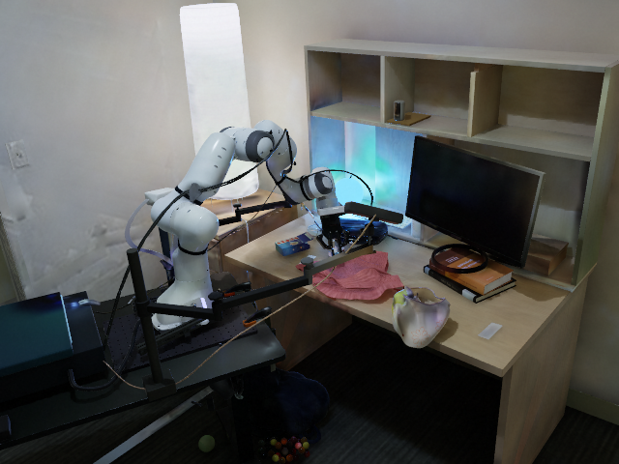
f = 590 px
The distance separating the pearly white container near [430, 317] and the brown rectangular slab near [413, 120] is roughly 0.9m.
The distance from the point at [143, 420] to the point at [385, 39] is 2.0m.
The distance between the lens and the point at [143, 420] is 2.6m.
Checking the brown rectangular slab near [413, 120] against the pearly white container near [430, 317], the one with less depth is the pearly white container.
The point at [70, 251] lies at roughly 2.9m from the camera.
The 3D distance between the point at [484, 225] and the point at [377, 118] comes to 0.7m.
